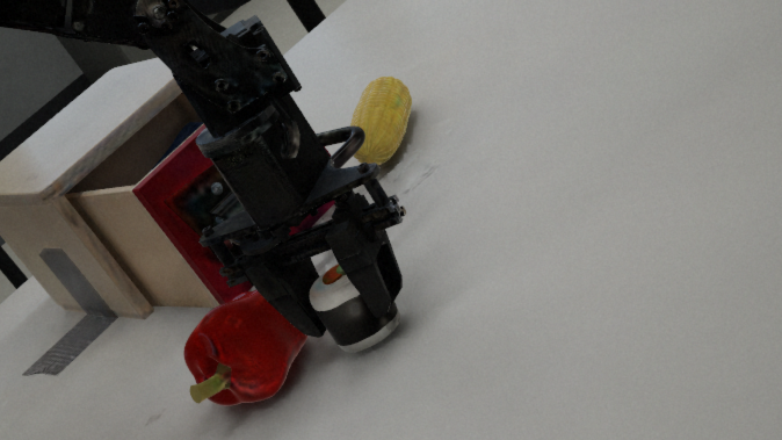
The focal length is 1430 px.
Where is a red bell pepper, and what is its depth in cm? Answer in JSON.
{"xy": [225, 344], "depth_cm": 68.3}
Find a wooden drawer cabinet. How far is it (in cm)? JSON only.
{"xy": [30, 224], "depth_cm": 91.3}
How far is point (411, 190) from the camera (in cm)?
82.0
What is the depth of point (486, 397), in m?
0.591
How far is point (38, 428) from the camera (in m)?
0.849
